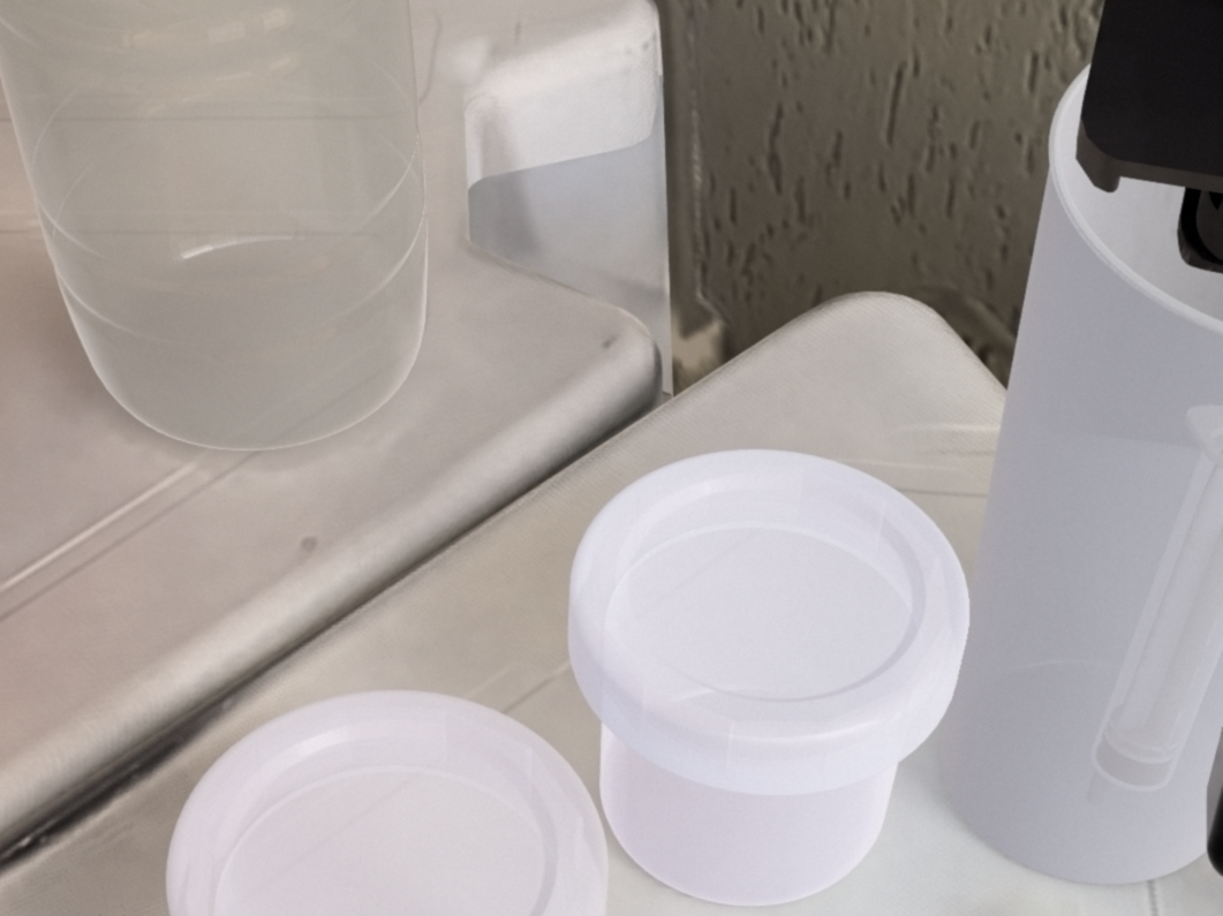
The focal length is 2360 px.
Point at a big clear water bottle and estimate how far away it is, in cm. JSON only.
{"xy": [278, 128], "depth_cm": 51.2}
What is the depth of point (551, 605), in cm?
57.0
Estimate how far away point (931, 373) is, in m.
0.623
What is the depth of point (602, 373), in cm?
62.1
